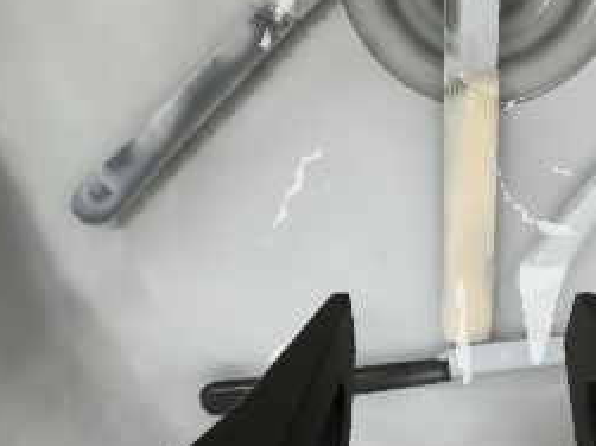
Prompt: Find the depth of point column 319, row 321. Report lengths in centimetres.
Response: Approximately 8.0 centimetres.

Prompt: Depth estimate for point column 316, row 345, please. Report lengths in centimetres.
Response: I'd estimate 7.2 centimetres.

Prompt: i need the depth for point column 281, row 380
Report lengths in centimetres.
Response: Depth: 6.5 centimetres.

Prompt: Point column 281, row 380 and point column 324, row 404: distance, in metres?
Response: Close to 0.009 metres.

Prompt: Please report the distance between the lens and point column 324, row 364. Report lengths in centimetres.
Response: The depth is 6.9 centimetres.

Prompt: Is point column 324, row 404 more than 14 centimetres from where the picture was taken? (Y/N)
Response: N

